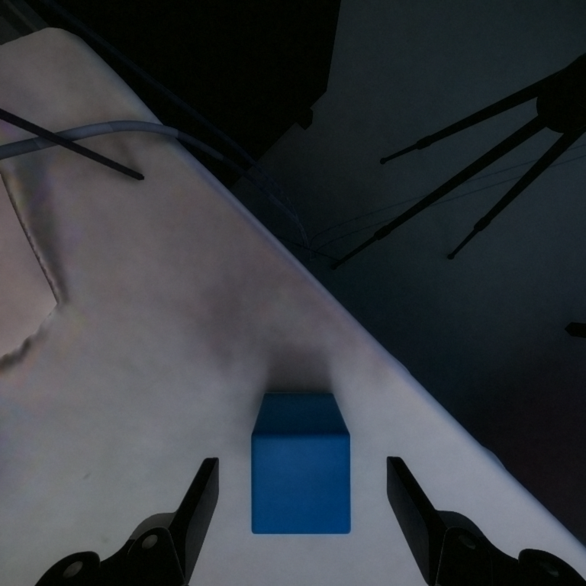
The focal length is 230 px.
What distance is the surface at <353, 152> from the camera at?
Somewhere near 36.1 in.

From where this photo was taken, how far away is the surface at <14, 297>?
Estimated at 5.8 in.

How much greater is the camera distance to the surface at <183, 129> than to the surface at <208, 24>?
by 4.7 in

depth from camera for the surface at <309, 210>
Around 36.1 in.

